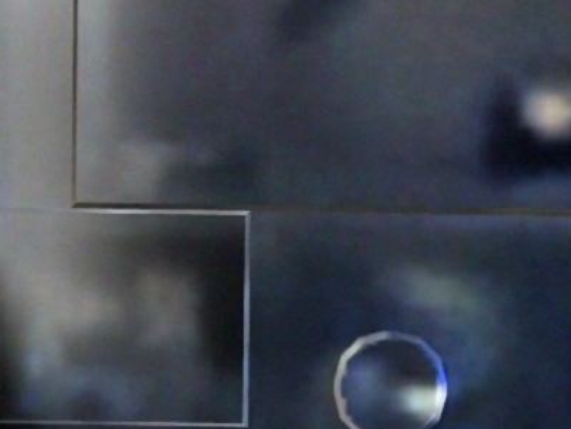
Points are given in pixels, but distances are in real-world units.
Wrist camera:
dist pixel (424,299) to pixel (263,233)? -> 16 millimetres.
So how far away from us is pixel (263,233) in this picture? -> 75 millimetres.
Say how far pixel (303,129) is from pixel (570,335). -> 30 millimetres.
